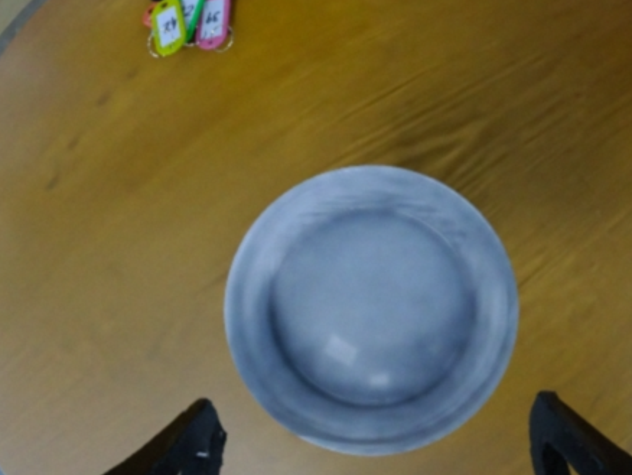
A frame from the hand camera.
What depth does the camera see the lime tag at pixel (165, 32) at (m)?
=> 0.206
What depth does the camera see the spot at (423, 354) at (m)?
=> 0.110
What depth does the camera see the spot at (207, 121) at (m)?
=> 0.211
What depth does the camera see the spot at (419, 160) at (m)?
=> 0.192
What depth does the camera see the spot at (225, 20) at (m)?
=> 0.209
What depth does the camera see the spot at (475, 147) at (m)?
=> 0.187
